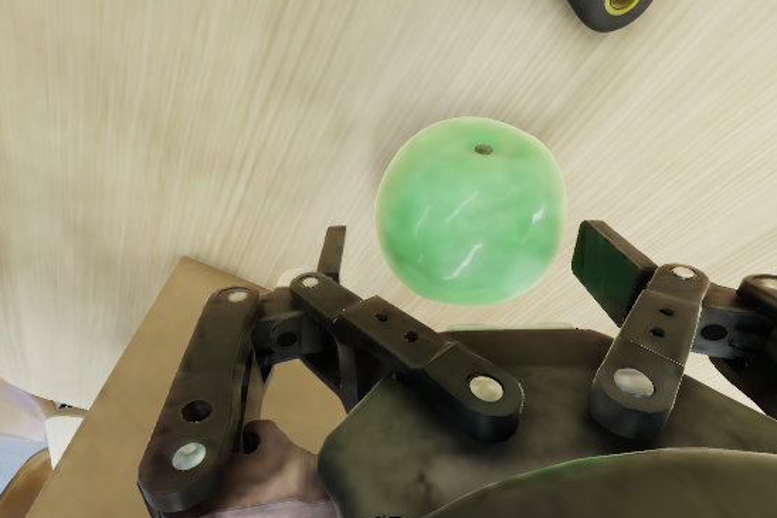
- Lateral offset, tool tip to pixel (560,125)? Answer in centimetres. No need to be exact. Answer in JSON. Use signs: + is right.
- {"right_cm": 5}
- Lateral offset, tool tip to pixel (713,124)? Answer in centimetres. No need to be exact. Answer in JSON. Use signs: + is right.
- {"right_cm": 12}
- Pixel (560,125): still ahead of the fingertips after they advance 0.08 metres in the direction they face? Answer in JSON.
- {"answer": false}
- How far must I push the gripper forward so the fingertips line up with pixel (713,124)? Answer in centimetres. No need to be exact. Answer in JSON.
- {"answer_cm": 4}
